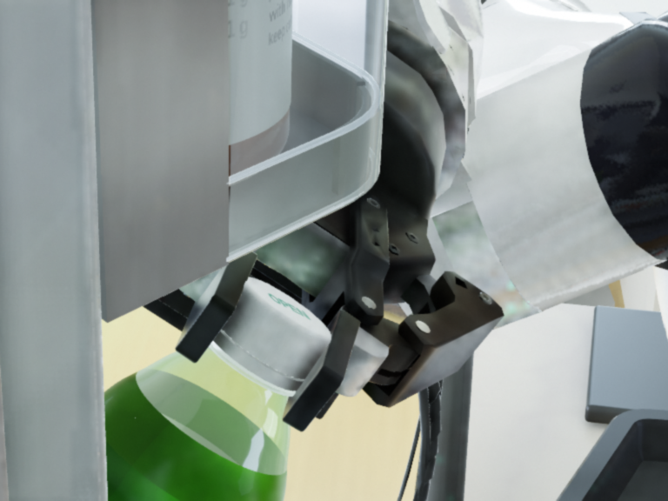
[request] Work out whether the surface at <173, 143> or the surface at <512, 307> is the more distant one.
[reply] The surface at <512, 307> lies farther out.
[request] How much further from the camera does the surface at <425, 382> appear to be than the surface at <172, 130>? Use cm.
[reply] It's 19.8 centimeters deeper.
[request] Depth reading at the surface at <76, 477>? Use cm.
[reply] 34.8 centimeters.
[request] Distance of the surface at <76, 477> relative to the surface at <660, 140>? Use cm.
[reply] Estimated: 37.9 centimeters.
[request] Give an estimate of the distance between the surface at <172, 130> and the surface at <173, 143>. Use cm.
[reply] ~0.3 centimeters
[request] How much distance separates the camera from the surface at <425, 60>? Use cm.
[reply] Around 62.1 centimeters.
